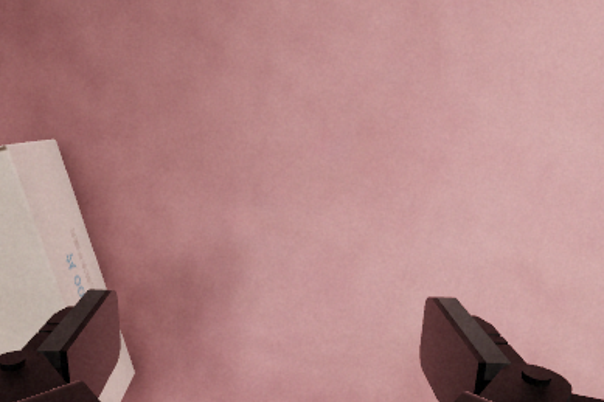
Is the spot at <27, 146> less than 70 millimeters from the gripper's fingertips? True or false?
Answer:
False.
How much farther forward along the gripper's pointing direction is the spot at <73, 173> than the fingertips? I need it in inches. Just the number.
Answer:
4.1
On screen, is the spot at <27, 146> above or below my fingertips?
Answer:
Above.
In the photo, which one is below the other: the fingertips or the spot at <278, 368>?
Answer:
The spot at <278, 368>.
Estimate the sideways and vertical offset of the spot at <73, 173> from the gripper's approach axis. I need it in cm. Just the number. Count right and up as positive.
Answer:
(-9.3, 2.3)
